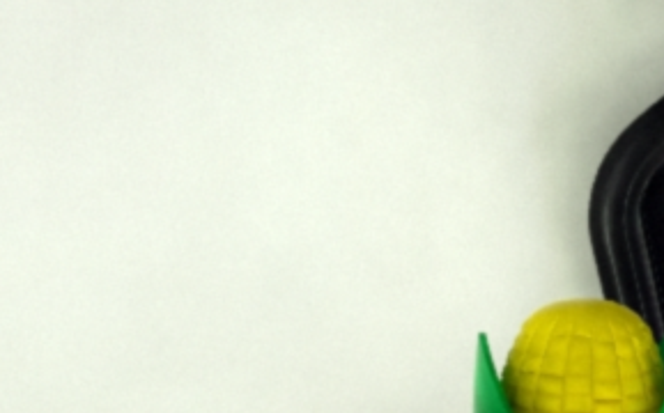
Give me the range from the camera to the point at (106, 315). 263 mm
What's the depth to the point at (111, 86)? 256 mm
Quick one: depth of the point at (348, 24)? 243 mm
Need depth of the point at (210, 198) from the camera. 254 mm
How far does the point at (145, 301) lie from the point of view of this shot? 260 mm
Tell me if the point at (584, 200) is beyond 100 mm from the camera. yep
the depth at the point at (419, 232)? 245 mm
